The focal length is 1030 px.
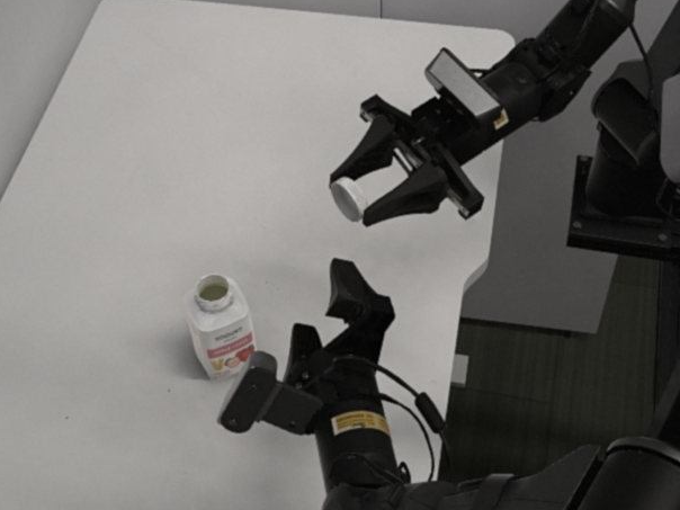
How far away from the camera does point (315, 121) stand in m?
1.331

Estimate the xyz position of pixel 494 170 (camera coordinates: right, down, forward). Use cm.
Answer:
(19.0, -10.4, 127.1)

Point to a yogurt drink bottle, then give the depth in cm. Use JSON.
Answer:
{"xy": [222, 352], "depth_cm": 106.0}

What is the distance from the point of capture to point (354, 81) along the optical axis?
137.4 cm

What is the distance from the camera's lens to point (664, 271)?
1.182 metres

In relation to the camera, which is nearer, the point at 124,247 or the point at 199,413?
the point at 199,413

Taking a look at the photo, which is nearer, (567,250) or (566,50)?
(566,50)

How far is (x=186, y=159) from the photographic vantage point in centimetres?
129.6

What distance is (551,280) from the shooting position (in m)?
1.870

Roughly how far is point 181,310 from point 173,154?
0.792 ft

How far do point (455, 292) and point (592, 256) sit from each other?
0.710 m

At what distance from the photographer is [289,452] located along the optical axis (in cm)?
104.4

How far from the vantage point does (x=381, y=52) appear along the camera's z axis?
4.620 feet

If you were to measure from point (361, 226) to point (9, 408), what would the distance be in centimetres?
44.5

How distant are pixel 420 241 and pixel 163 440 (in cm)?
37.6

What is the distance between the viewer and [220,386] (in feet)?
3.586

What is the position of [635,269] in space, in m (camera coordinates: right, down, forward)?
(0.597, 0.030, 2.096)

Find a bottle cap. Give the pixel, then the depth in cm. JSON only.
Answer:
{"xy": [350, 203], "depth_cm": 90.1}

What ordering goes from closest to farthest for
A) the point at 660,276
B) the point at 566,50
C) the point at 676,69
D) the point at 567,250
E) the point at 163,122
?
the point at 566,50, the point at 676,69, the point at 660,276, the point at 163,122, the point at 567,250
